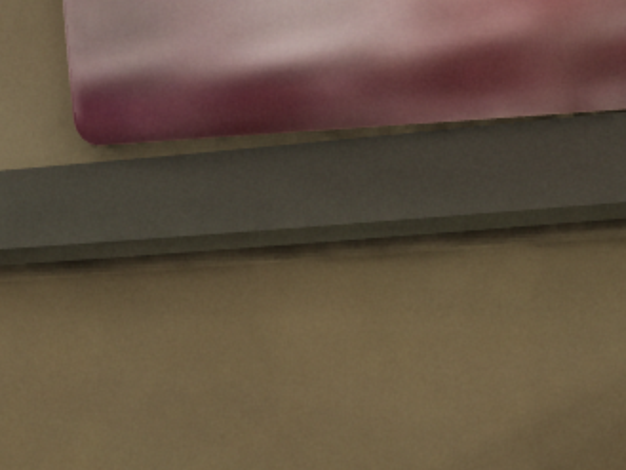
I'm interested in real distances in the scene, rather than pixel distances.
(1) distance point column 590, row 423 and point column 259, row 231
Solution: Roughly 10.4 centimeters in a straight line.
(2) distance point column 149, row 282 and point column 381, row 4
Solution: Roughly 8.9 centimeters in a straight line.
(3) distance point column 505, row 301 and point column 174, row 415
Solution: Roughly 8.4 centimeters in a straight line.
